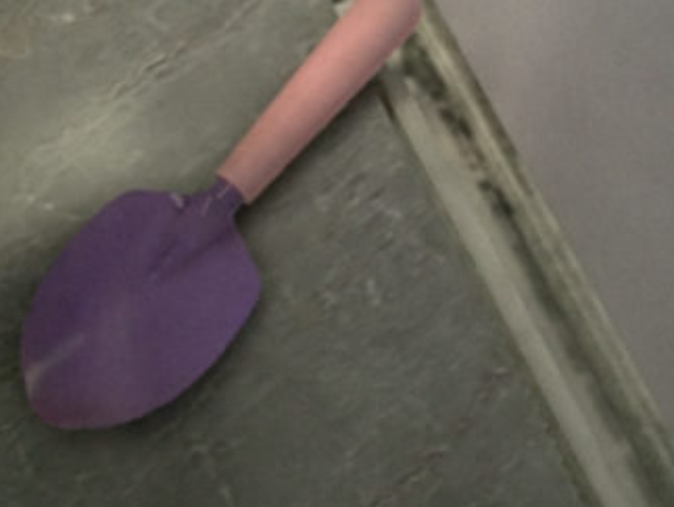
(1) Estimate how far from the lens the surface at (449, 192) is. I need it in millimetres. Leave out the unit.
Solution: 354
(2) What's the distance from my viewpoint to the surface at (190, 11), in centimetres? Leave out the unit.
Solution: 34.3
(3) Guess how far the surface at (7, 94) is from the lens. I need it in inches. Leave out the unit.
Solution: 12.6
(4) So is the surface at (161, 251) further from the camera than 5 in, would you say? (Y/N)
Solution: Y
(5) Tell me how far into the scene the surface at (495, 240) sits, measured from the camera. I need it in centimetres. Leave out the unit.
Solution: 38.9
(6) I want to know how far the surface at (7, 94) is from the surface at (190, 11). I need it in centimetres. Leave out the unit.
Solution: 8.2
